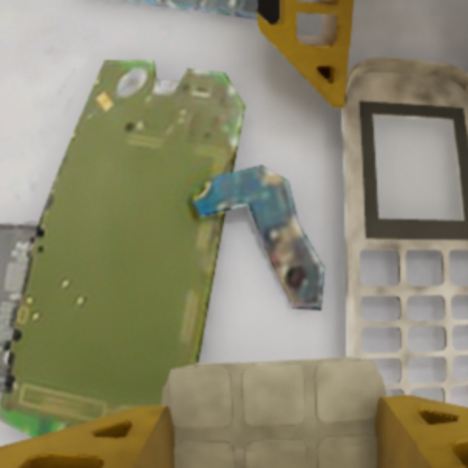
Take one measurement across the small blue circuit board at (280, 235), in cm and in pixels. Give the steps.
Real size: about 4.3 cm
Edges: (222, 175), (324, 279)
Size in the image = sqrt((324 - 222)^2 + (279 - 175)^2) = 146 px
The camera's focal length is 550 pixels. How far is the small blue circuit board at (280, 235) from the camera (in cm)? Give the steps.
Distance = focal length * real size / size in the image = 550 * 4.3 / 146 = 16.2 cm
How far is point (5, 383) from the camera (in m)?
0.140
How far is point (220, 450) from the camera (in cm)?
8.8
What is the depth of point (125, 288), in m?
0.151
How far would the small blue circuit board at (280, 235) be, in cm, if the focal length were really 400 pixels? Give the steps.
Distance = focal length * real size / size in the image = 400 * 4.3 / 146 = 11.8 cm
